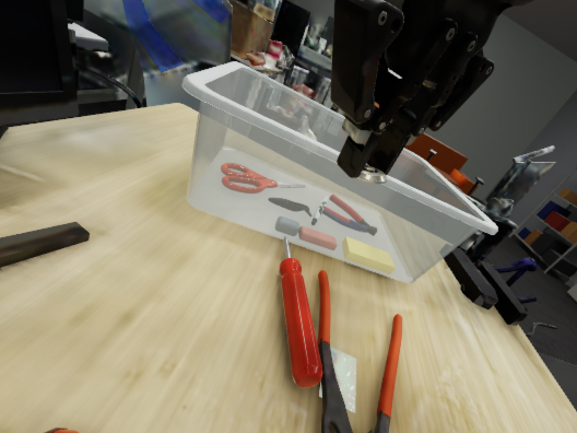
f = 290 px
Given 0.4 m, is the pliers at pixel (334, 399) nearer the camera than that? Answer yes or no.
yes
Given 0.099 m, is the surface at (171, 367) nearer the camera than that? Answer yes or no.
no
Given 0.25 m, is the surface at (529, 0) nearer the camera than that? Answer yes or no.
yes
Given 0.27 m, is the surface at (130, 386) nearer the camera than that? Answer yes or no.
yes
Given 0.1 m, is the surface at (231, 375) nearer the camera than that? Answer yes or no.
no
